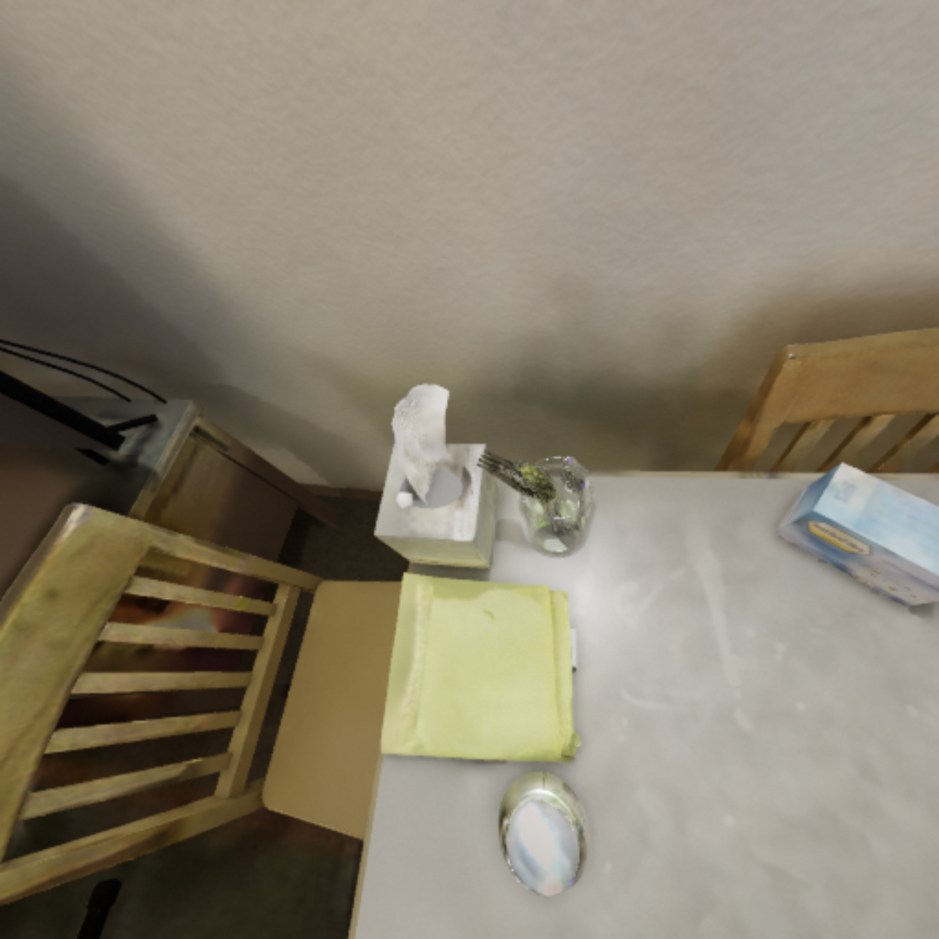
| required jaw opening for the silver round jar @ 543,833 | 2.4 inches |
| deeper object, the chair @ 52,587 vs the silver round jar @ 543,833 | The chair |
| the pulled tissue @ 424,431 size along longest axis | 4.5 inches |
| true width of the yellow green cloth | 8.0 inches |
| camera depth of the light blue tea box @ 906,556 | 14.0 inches |
